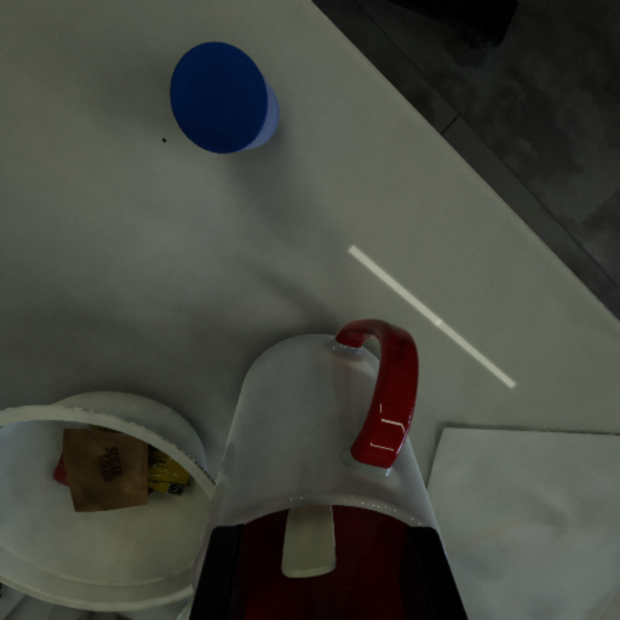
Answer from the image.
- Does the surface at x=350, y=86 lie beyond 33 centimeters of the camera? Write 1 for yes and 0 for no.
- 0
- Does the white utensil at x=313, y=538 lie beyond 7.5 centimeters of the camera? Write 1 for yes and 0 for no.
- 1
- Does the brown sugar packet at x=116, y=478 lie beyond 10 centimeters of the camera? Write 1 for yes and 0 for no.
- 1
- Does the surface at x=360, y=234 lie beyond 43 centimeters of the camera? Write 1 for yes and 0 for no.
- 0
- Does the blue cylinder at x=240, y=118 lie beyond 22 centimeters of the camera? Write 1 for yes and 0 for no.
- 0
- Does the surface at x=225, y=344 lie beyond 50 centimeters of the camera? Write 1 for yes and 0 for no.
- 0
